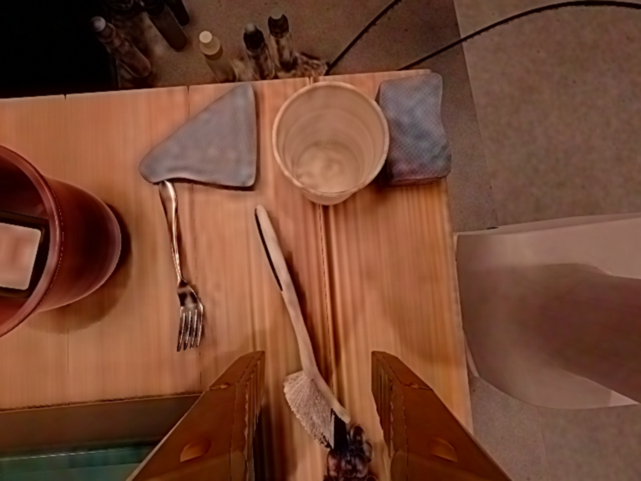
1. Tell me the distance from the camera to the silver fork at x=192, y=309. Use millimeters. Answer in JSON.
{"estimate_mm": 216}
2. Can you tell me whether point x=43, y=133 or the bottle at x=115, y=47 is closer to the camera? Answer in JSON.
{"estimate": "point x=43, y=133"}
3. How far from the cream round container at x=348, y=138 is the silver fork at x=192, y=309, in millimeters? Answer in JSON.
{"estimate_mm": 258}
4. I want to know how far the cream round container at x=348, y=138 is from the camera. Use millimeters. Answer in JSON.
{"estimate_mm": 207}
5. Give me the difference in range between point x=249, y=124 and point x=77, y=248, the first being farther. Use millimeters. Answer in JSON.
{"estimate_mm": 59}
